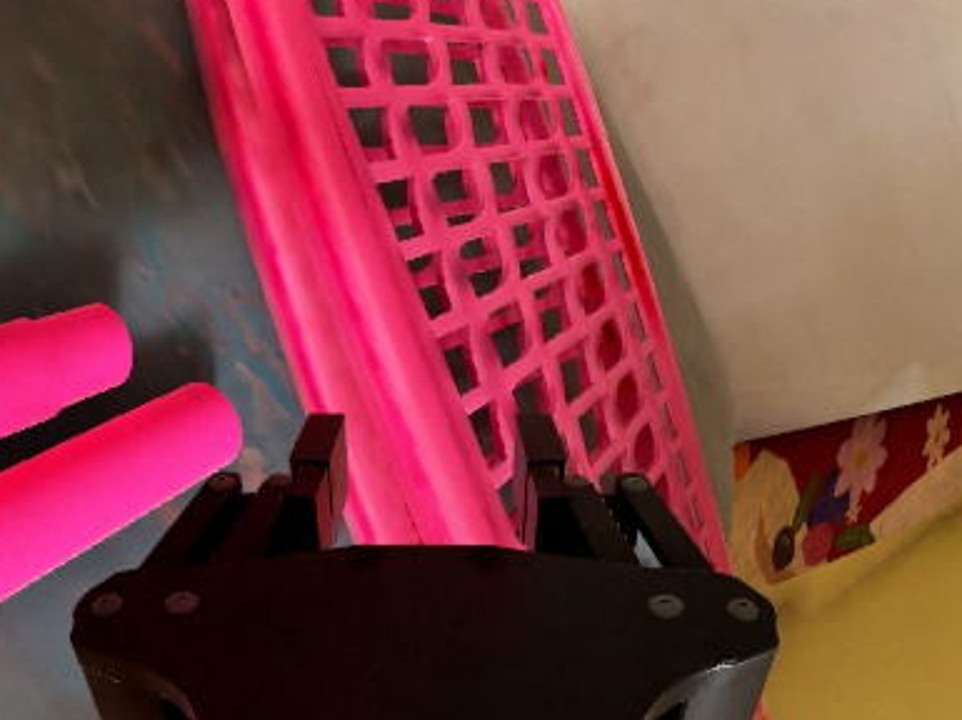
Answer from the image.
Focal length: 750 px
TCP centering move for the pink grid shelf at (448,488): Right: 0.4 cm, then down: 5.3 cm.
the spot at pixel (363,206) horizontal offset from tool tip: Left: 2.4 cm.
the pink grid shelf at (448,488) depth along approach from the fingertips: 8.0 cm.
sideways move to the spot at pixel (163,443): Left: 6.9 cm.
the spot at pixel (163,443) along-axis offset from the jaw tips: 2.9 cm.
depth at the spot at pixel (363,206): 24.9 cm.
